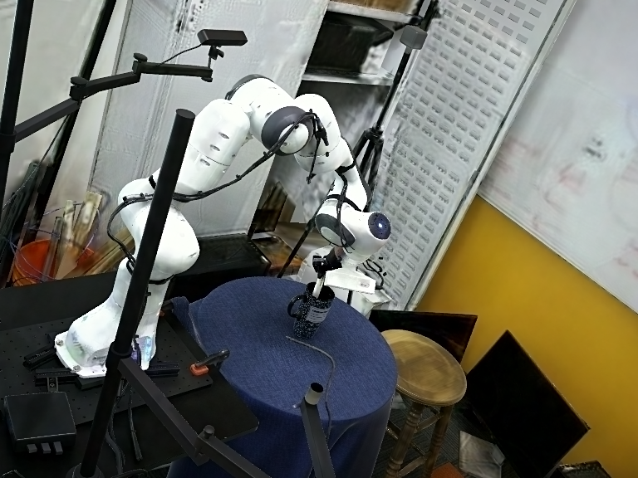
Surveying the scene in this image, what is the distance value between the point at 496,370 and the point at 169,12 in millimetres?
1880

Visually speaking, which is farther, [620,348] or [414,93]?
[414,93]

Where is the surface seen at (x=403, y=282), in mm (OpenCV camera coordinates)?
(377, 195, 3286)

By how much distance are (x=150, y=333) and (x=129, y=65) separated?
1.265m

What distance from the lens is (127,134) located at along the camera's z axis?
2593 millimetres

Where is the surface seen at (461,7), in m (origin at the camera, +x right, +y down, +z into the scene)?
(0.575, -0.937, 2.963)

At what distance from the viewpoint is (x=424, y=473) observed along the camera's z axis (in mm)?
2730

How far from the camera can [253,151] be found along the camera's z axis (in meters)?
2.850

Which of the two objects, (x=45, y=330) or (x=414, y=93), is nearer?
(x=45, y=330)

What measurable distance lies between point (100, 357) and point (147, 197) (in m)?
0.372

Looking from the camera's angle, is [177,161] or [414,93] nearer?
[177,161]

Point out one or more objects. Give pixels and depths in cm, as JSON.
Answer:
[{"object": "stool", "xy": [443, 381], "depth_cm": 243.9}, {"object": "black speckled mug", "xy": [319, 306], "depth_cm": 205.1}, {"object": "slat", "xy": [77, 233], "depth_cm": 270.7}, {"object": "flat black box", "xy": [54, 431], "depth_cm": 139.5}]

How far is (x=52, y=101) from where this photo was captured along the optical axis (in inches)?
99.44

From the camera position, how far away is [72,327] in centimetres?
158.9

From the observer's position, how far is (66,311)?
69.05 inches

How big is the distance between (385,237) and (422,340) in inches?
36.66

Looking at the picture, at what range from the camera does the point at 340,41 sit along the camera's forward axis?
289.1 centimetres

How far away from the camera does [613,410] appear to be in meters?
2.888
